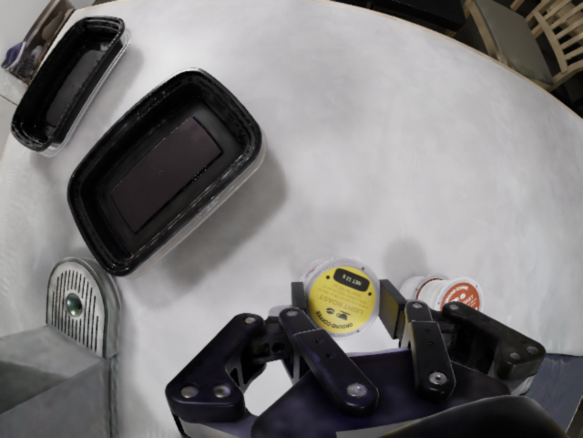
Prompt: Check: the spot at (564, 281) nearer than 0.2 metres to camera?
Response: No

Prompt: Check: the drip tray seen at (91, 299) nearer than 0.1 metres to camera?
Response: No

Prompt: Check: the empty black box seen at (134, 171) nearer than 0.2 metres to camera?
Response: No

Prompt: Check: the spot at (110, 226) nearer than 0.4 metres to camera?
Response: Yes

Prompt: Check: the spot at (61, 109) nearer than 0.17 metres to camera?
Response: No

